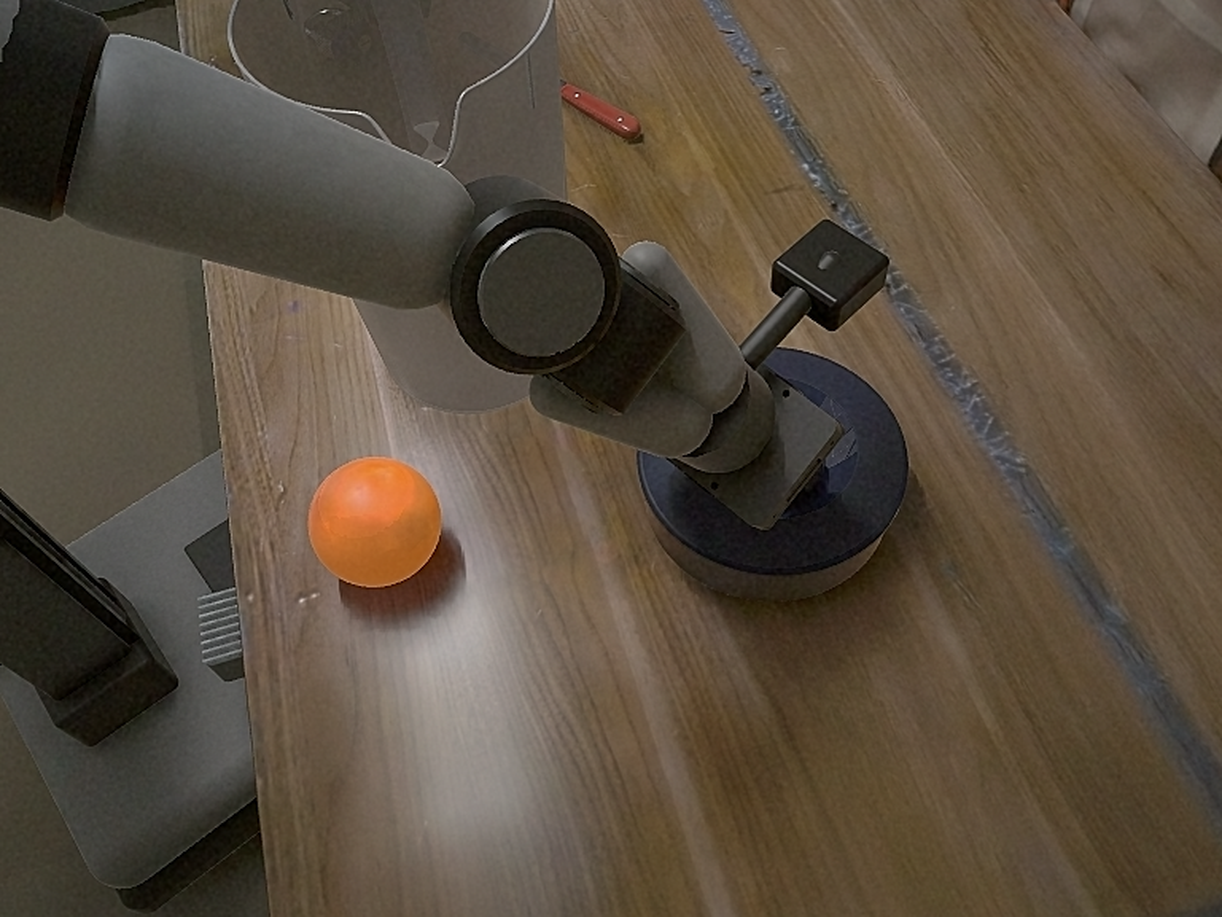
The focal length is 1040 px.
Verify: width of the orange at column 381, row 537 > 1 inch? Yes or no?
Answer:
yes
